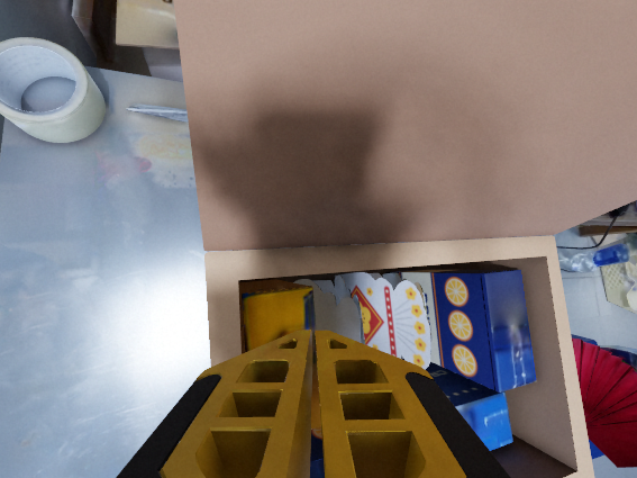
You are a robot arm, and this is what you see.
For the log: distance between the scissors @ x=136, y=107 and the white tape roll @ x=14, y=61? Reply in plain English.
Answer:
Roughly 4.6 inches.
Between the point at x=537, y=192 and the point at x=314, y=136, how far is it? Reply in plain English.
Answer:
Around 6.3 inches, point to point.
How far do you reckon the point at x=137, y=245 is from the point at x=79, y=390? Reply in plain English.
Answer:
The distance is about 6.7 inches.
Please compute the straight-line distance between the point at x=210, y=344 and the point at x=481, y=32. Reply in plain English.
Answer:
Straight line: 7.3 inches.
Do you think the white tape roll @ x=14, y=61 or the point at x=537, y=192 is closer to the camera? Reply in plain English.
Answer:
It looks like the point at x=537, y=192 is nearer.
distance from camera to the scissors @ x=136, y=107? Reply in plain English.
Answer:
The camera is 13.6 inches from the scissors @ x=136, y=107.
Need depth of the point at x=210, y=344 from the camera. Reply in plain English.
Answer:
6.5 inches or so.
